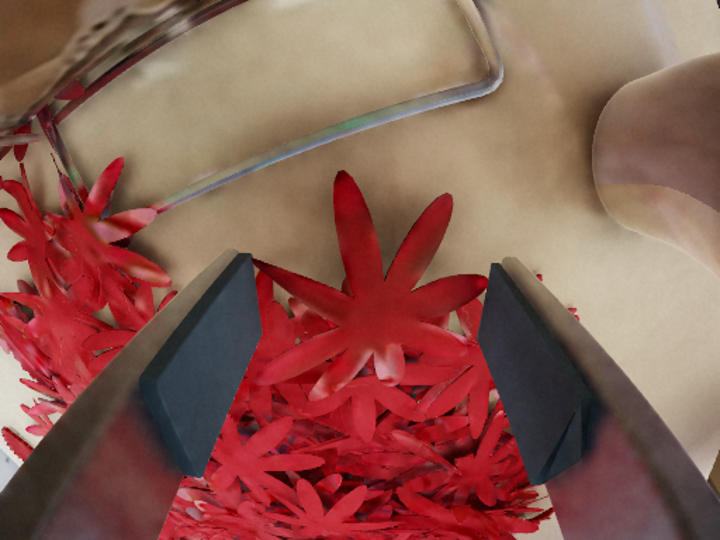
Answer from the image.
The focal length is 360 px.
> Camera distance of the wire stand at pixel (217, 180)? I need it in mm. Reply in plain English.
The distance from the camera to the wire stand at pixel (217, 180) comes out to 94 millimetres.
> The wire stand at pixel (217, 180) from the red cutout at pixel (377, 328), distance? I need it in mm. Reply in plain English.
The red cutout at pixel (377, 328) lies at a distance from the wire stand at pixel (217, 180) of about 60 millimetres.
> Report the depth value at the spot at (466, 326). I need it in mm. Reply in plain English.
Measured from the camera, the spot at (466, 326) is 113 millimetres away.
> For the log: distance between the spot at (466, 326) and the spot at (501, 457)? I need it in mm. Reply in plain English.
Taking depth into account, the spot at (466, 326) and the spot at (501, 457) are 72 millimetres apart.
> Seen from the camera, which is farther off, the spot at (501, 457) or the spot at (348, 180)? Reply in plain English.
Between the spot at (501, 457) and the spot at (348, 180), the more distant from the lens is the spot at (501, 457).
> Let me know the depth of the red cutout at pixel (377, 328). I need it in mm. Reply in plain English.
The range from the camera to the red cutout at pixel (377, 328) is 83 millimetres.
